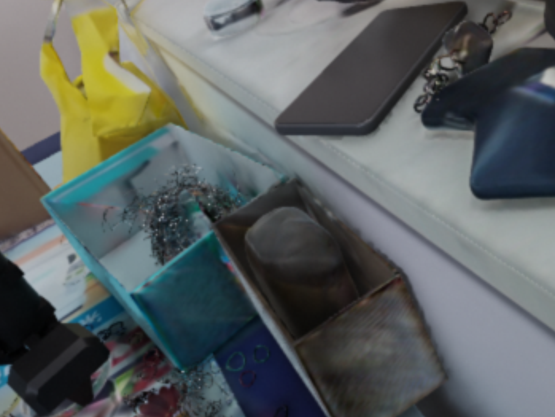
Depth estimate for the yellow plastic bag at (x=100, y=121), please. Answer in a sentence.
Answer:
The picture puts the yellow plastic bag at (x=100, y=121) at a depth of 77.9 centimetres.
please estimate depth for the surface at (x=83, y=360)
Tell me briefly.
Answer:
The depth of the surface at (x=83, y=360) is 47.5 centimetres.
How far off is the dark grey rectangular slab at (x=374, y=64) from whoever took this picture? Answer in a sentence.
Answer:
The estimated depth of the dark grey rectangular slab at (x=374, y=64) from the camera is 40.7 centimetres.
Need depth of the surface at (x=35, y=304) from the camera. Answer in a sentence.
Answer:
From the look of it, the surface at (x=35, y=304) is 52.2 centimetres from the camera.
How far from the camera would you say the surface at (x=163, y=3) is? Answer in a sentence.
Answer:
Measured from the camera, the surface at (x=163, y=3) is 82.5 centimetres away.
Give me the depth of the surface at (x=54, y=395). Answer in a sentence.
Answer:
The distance from the camera to the surface at (x=54, y=395) is 46.6 centimetres.
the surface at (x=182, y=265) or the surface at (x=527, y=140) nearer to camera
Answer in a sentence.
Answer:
Comparing the surface at (x=182, y=265) and the surface at (x=527, y=140), the smaller distance from the camera belongs to the surface at (x=527, y=140).
